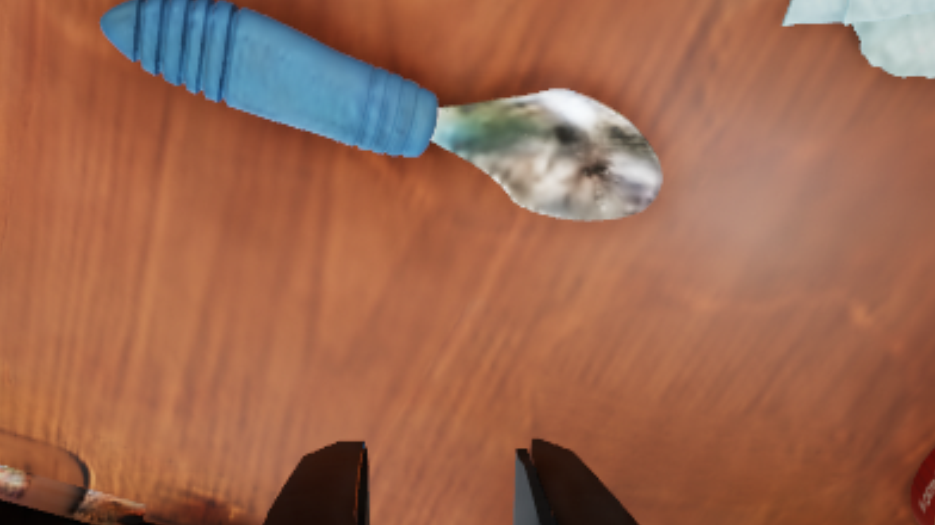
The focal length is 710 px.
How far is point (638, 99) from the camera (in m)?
0.169
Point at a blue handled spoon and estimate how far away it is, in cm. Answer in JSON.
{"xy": [208, 41], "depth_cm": 16.1}
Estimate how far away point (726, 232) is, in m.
0.184
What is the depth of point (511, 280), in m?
0.196
